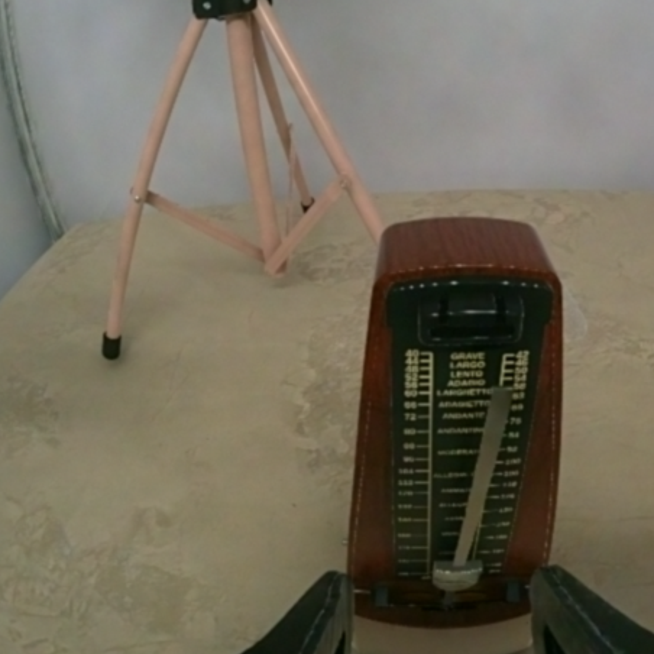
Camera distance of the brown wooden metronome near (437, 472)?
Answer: About 10.8 cm
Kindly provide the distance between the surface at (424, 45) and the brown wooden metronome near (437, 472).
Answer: About 53.3 cm
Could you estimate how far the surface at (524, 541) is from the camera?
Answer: About 12.6 cm
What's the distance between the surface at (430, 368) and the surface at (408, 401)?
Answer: About 1.1 cm
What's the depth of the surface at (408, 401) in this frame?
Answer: About 9.6 cm
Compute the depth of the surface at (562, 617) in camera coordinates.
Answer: About 5.9 cm
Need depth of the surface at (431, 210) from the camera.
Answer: About 53.3 cm
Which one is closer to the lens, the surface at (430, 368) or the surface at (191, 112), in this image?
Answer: The surface at (430, 368)
